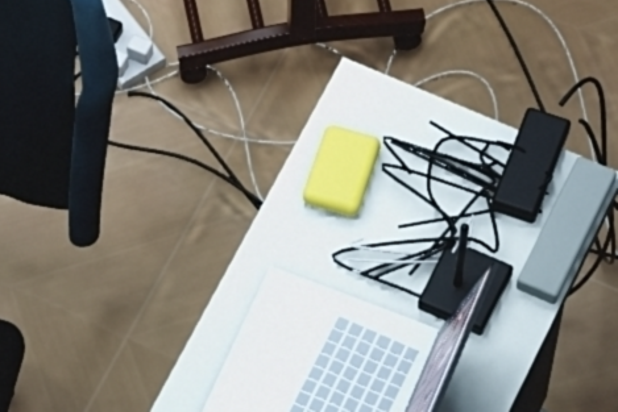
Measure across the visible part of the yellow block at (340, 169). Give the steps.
True span ≈ 7.5 cm
Edge pixels: (313, 160), (368, 179)
Span in the image = √((368 - 313)² + (179 - 160)²) = 58 px
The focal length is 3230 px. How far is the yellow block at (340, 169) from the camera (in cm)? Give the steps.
Distance from the camera = focal length · true span / span in the image = 3230 · 7.5 / 58 = 417.7 cm
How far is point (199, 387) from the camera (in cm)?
403.0
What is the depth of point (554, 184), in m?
4.155
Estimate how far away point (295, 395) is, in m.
4.002
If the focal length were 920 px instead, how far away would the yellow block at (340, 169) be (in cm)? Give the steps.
Distance from the camera = focal length · true span / span in the image = 920 · 7.5 / 58 = 119.0 cm
